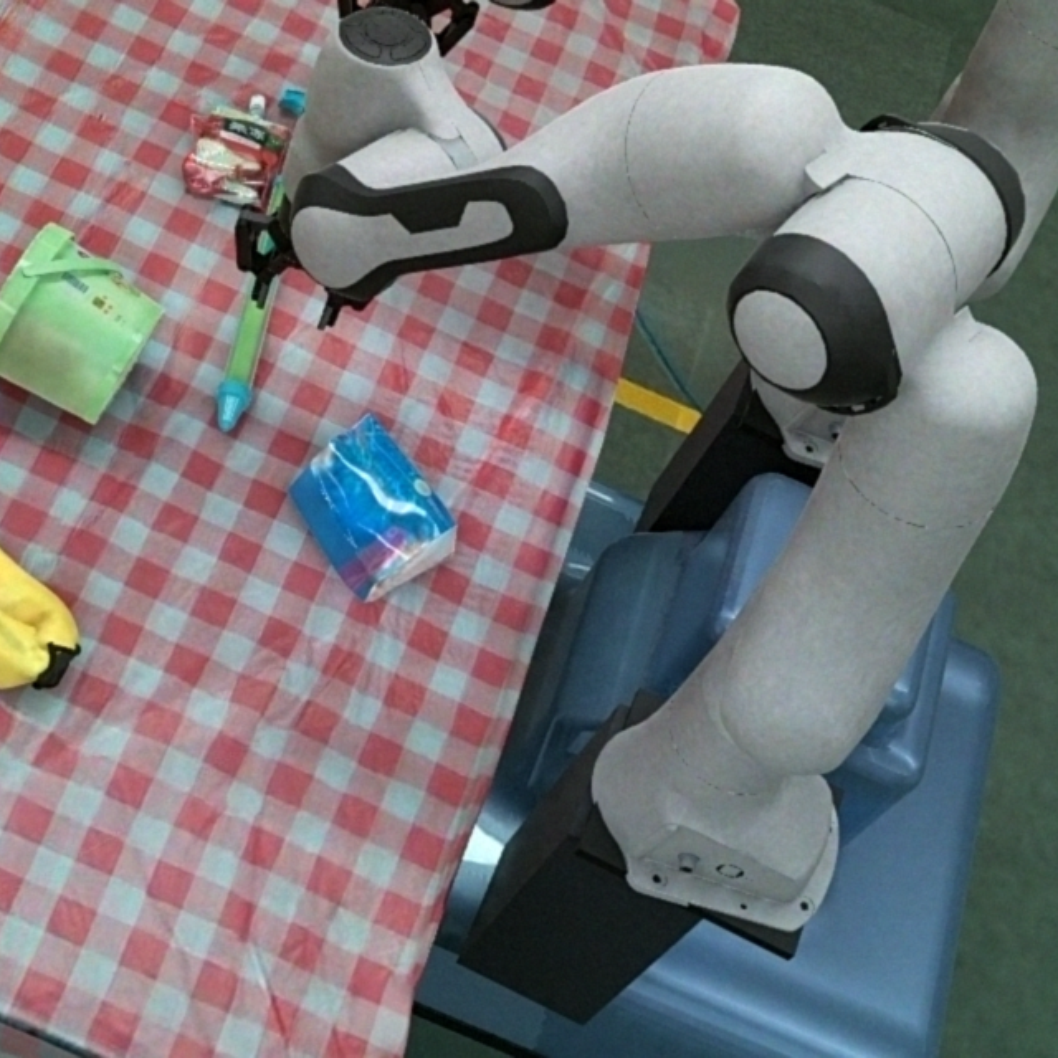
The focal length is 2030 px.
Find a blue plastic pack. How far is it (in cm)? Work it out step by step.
Location: (347, 516)
Edges: (327, 444), (415, 576)
Apparent size = sqrt((415 - 327)^2 + (576 - 444)^2) = 159 px
Actual size ≈ 14.1 cm
Distance = focal length * actual size / apparent size = 2030 * 14.1 / 159 = 180.0 cm
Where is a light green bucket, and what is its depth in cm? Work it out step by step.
Location: (85, 328)
Edges: (29, 390), (108, 259)
Apparent size = sqrt((108 - 29)^2 + (390 - 259)^2) = 153 px
Actual size ≈ 13.1 cm
Distance = focal length * actual size / apparent size = 2030 * 13.1 / 153 = 173.8 cm
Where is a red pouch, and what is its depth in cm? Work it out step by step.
Location: (225, 166)
Edges: (193, 139), (280, 163)
Apparent size = sqrt((280 - 193)^2 + (163 - 139)^2) = 90 px
Actual size ≈ 8.7 cm
Distance = focal length * actual size / apparent size = 2030 * 8.7 / 90 = 196.2 cm
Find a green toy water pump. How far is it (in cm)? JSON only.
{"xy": [243, 357], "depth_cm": 184.9}
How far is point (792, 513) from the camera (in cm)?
191.6
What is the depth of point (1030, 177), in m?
1.65
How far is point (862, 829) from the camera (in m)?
1.99
